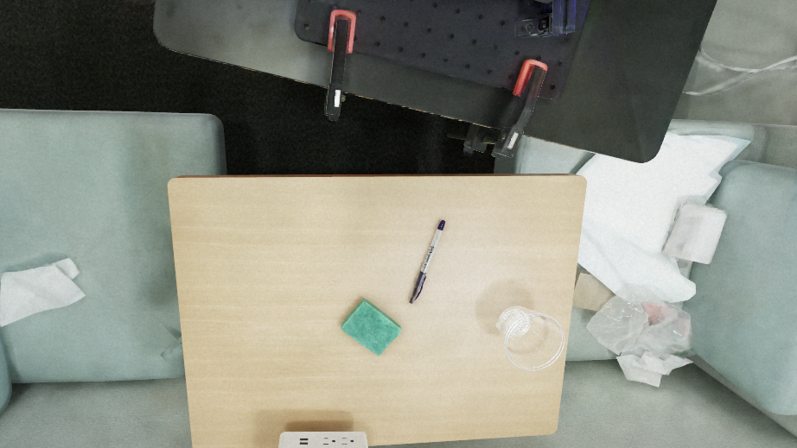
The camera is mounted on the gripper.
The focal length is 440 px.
What is the forward (approach-axis) distance from the jaw tips to pixel (418, 46) (centimeters)? A rough figure will do. Answer: Close to 44 centimetres.
You're trying to reach pixel (418, 46). Move left or right? Answer: Right, as far as I can tell.
